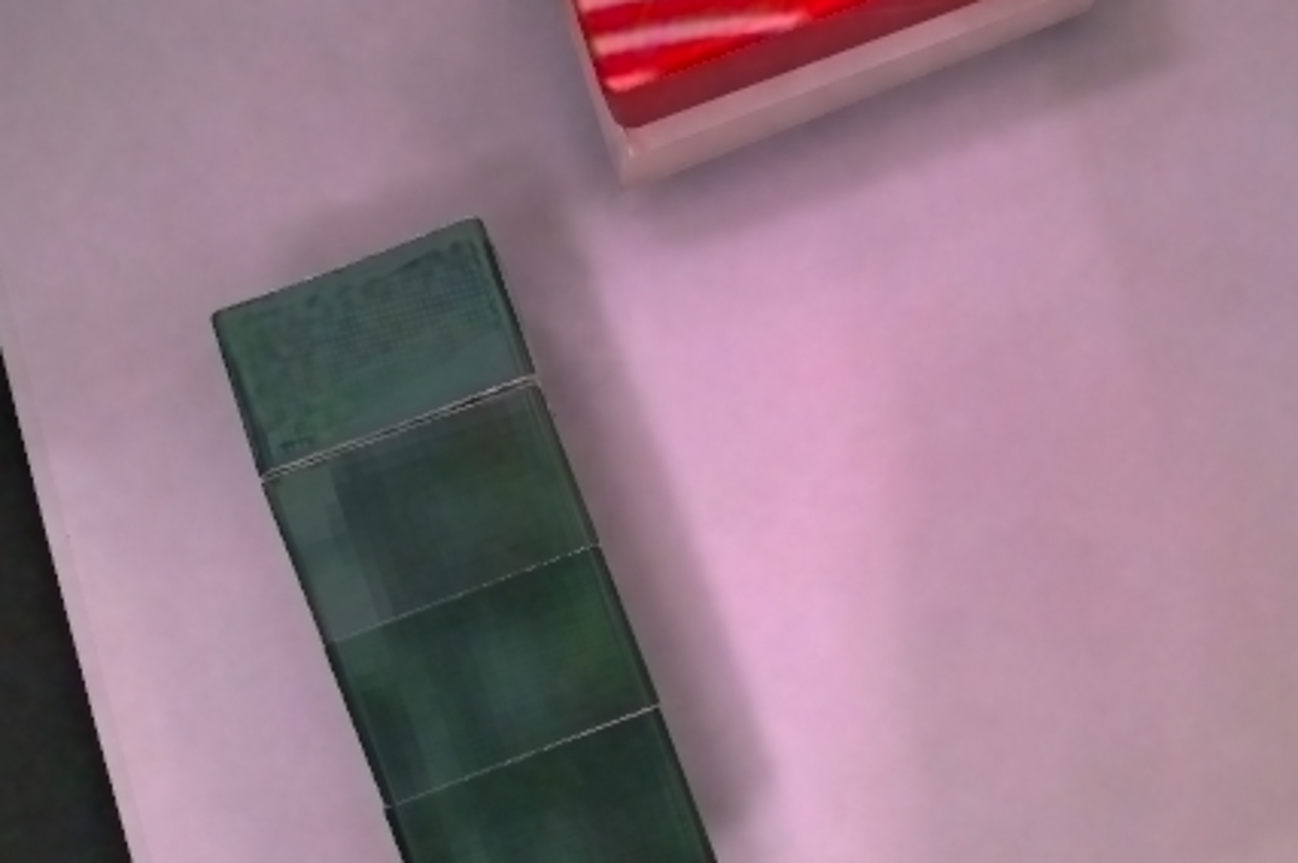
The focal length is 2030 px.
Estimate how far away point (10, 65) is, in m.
0.288
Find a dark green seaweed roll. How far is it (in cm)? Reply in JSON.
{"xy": [457, 299], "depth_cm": 25.5}
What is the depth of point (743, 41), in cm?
26.3
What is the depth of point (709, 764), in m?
0.293
